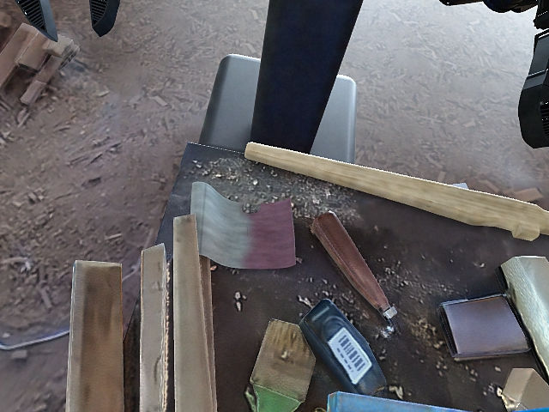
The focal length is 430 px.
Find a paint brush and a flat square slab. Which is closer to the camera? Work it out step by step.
Paint brush: at (275, 393), depth ≈ 44.0 cm
Flat square slab: at (495, 335), depth ≈ 50.6 cm
Compare the depths: 44.0 < 50.6
Answer: paint brush
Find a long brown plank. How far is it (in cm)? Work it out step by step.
Position in the image: (87, 330)
Opposite edges: (69, 336), (122, 336)
Apparent size = 122 − 69 = 53 px
Physical size ≈ 5.0 cm
Distance from the camera = focal length × physical size ÷ apparent size = 430 × 5.0 ÷ 53 = 40.6 cm
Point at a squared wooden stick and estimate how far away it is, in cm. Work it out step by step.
Position in the image: (154, 299)
Opposite edges: (140, 327), (165, 327)
Apparent size = 165 − 140 = 25 px
Physical size ≈ 2.6 cm
Distance from the camera = focal length × physical size ÷ apparent size = 430 × 2.6 ÷ 25 = 44.7 cm
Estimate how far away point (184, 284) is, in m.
0.425
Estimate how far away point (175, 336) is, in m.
0.400
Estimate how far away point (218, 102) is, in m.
1.300
